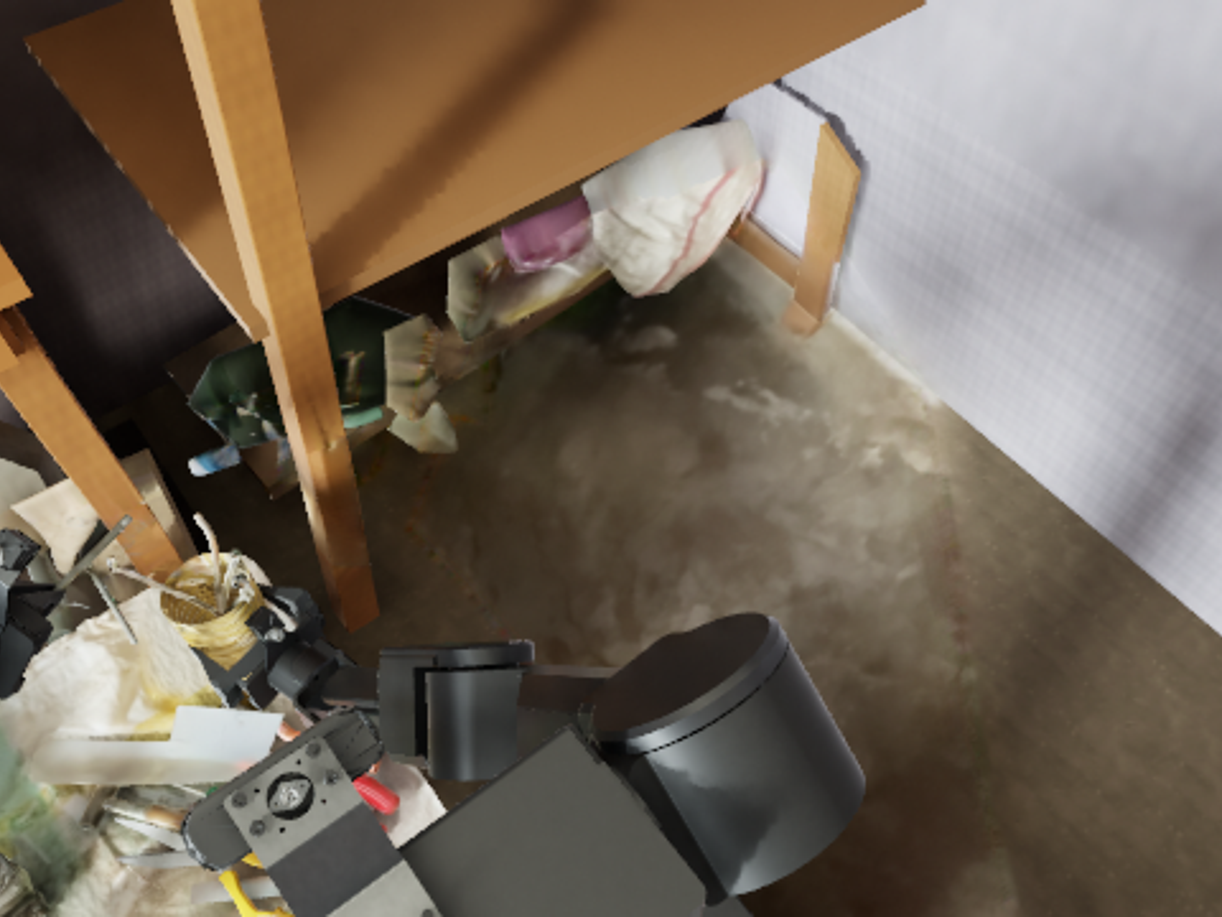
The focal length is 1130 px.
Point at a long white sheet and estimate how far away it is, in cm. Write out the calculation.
Position in the image: (197, 752)
Edge pixels: (43, 745), (272, 745)
Span in the image = 272 - 43 = 229 px
Physical span ≈ 25.5 cm
Depth = focal length · physical span / span in the image = 1130 · 25.5 / 229 = 125.8 cm
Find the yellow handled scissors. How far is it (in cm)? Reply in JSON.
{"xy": [174, 862], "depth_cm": 116.2}
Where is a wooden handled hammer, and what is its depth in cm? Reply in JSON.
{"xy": [105, 793], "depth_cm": 119.8}
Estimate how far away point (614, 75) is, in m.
1.382
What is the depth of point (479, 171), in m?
1.276
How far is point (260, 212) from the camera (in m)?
1.019
